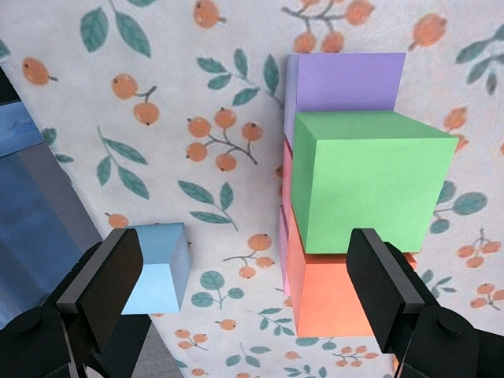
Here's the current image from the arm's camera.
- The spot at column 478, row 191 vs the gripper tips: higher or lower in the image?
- Higher
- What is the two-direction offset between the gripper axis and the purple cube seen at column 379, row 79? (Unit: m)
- Right 0.090 m, up 0.053 m
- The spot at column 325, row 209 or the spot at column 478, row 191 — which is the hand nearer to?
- The spot at column 325, row 209
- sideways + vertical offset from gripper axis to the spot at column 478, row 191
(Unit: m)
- Right 0.256 m, down 0.070 m
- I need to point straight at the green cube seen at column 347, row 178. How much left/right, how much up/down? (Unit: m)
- Right 0.053 m, up 0.011 m
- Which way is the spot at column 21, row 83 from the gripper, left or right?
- Left
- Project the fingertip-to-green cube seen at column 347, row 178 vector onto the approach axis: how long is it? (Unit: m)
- Around 0.034 m
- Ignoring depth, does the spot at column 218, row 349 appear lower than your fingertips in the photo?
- Yes
